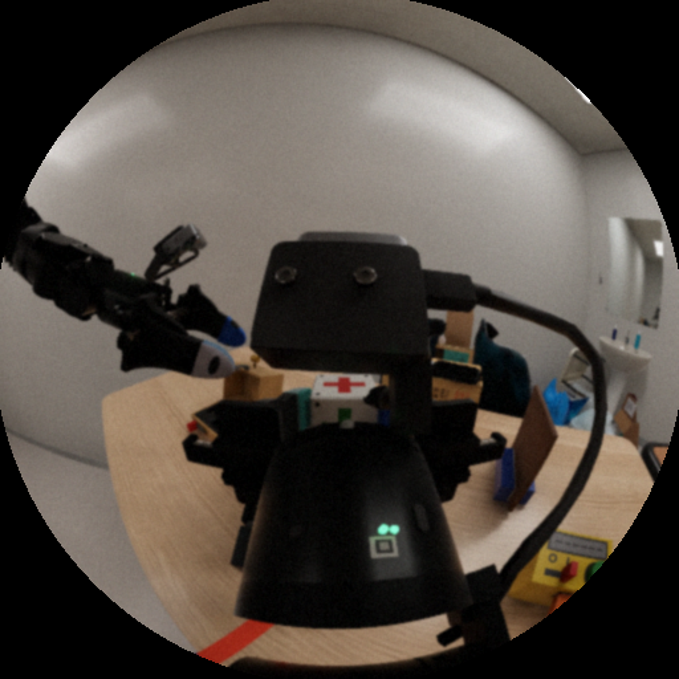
Input: What depth does the camera see the dark brown panel seen at 523,490 at (centimetres)?
Output: 17.4
Input: What depth does the camera see the black fur cloth seen at 455,369 at (centimetres)?
Output: 36.4
Input: What depth does the camera see the point at 207,118 at (centimetres)?
Output: 54.5
Input: What depth does the camera see the point at 409,155 at (centimetres)?
Output: 75.4
Input: What depth does the camera see the point at 179,333 at (centimetres)?
Output: 14.7
Input: What depth does the camera see the point at 401,155 at (centimetres)?
Output: 74.9
Input: 61 cm — is the point at 443,249 closer than that to the camera? Write 1 for yes and 0 for no.
Output: 0
Input: Distance of the point at 135,324 from camera < 7 cm? Write 1 for yes and 0 for no.
Output: 0
